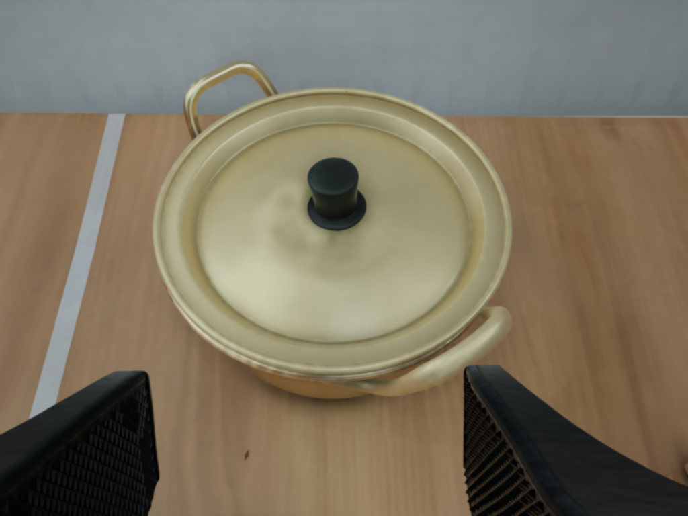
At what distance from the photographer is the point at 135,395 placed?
111 millimetres

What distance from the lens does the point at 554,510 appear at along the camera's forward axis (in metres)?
0.065

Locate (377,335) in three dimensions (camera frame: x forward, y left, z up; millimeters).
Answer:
(291, -15, -34)

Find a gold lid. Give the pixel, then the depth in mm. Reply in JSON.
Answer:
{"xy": [357, 180], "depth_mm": 297}

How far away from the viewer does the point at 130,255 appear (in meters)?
0.397

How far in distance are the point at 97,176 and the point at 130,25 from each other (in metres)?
0.096

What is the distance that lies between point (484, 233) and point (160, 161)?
0.229 metres

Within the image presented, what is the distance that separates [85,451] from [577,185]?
388mm

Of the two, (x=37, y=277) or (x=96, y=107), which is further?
(x=96, y=107)

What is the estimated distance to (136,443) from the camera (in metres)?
0.110

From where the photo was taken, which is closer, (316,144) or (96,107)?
(316,144)

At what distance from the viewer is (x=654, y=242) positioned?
40.2 cm

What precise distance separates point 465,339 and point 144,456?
170mm

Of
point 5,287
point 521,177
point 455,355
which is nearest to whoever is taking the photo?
point 455,355

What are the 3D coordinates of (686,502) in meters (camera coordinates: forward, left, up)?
(0.065, -0.033, -0.024)

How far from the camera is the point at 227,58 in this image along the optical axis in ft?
1.391

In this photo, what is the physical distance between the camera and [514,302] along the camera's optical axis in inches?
14.90

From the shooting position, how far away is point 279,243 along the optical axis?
30.7 centimetres
